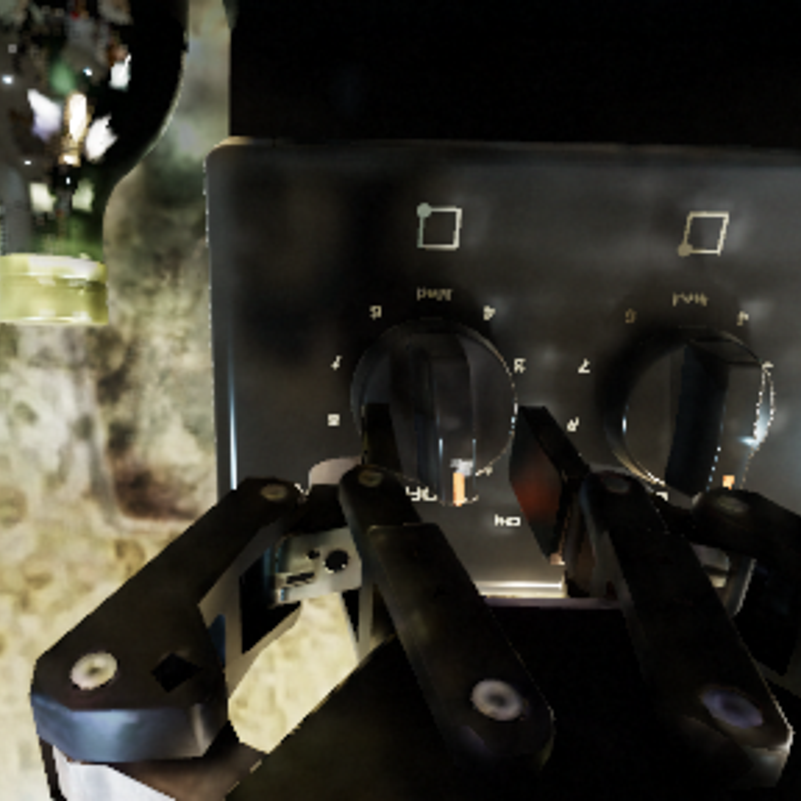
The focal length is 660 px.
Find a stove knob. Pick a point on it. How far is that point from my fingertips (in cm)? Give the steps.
Where the fingertips would meet: at (446, 440), depth ~ 17.3 cm
Stove knob: at (718, 413), depth ~ 17.3 cm
Ahead = object depth - fingertip depth = 17.3 - 17.3 = 0.0 cm
Right of the fingertips ~ 7.1 cm
Down from the fingertips ~ -0.7 cm
Distance = sqrt(ahead**2 + right**2 + down**2) = sqrt(0.0**2 + 7.1**2 + (-0.7)**2) = 7.1 cm
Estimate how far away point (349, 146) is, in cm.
17.9
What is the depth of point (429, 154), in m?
0.177
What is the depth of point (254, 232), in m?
0.184
